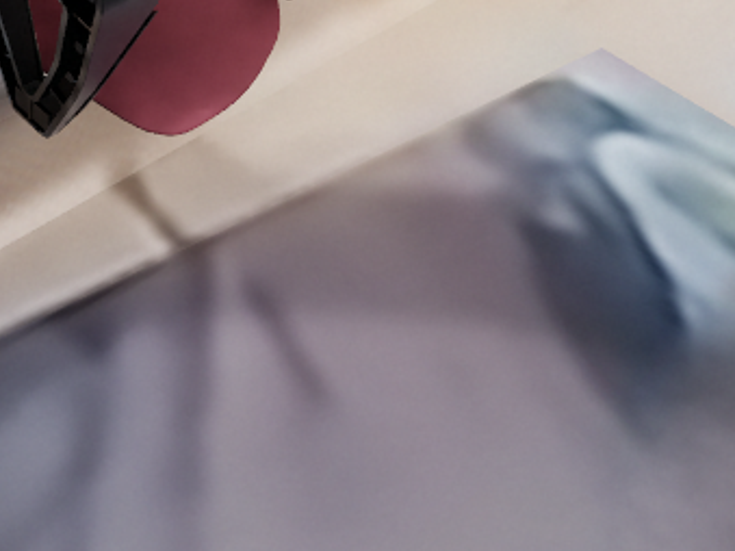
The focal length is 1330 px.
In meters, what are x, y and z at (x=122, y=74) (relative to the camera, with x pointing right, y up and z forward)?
(-0.059, 0.049, 0.316)

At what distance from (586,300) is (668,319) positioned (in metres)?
0.026

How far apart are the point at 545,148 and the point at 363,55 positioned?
0.079m

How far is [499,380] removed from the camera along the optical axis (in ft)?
1.345

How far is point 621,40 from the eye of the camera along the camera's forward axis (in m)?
0.539

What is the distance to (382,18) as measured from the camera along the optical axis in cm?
51.6

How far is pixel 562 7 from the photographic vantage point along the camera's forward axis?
0.549 m

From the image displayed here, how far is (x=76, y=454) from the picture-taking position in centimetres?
36.8

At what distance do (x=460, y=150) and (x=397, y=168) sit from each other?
1.03 inches

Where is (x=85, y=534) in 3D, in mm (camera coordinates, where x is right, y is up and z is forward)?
(-75, -68, 353)

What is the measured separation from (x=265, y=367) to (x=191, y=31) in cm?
11.2

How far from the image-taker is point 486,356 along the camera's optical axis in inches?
16.36

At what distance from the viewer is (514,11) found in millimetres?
542

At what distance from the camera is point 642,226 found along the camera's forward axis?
1.528 feet

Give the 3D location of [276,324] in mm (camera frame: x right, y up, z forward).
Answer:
(-28, -15, 411)

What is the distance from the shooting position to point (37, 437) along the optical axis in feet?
1.213
